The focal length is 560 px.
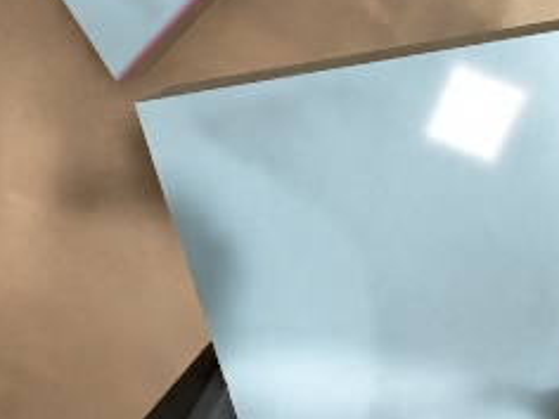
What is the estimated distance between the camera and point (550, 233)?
7.9 centimetres

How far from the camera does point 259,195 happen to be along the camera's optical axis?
84 millimetres

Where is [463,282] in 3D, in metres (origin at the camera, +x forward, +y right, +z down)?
(0.084, 0.029, 0.011)

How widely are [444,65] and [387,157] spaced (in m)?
0.014

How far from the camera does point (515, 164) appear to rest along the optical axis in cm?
7.6

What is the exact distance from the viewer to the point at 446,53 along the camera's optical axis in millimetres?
73

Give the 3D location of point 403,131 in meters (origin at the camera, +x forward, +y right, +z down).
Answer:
(0.077, 0.017, -0.011)

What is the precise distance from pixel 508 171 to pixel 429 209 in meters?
0.012

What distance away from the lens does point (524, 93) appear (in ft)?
0.239

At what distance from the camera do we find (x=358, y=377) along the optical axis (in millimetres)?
92

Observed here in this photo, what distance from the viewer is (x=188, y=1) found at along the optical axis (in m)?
0.126

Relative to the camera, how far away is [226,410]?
3.73 inches

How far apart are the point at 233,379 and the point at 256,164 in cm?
3.8

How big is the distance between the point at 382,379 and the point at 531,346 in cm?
2.5
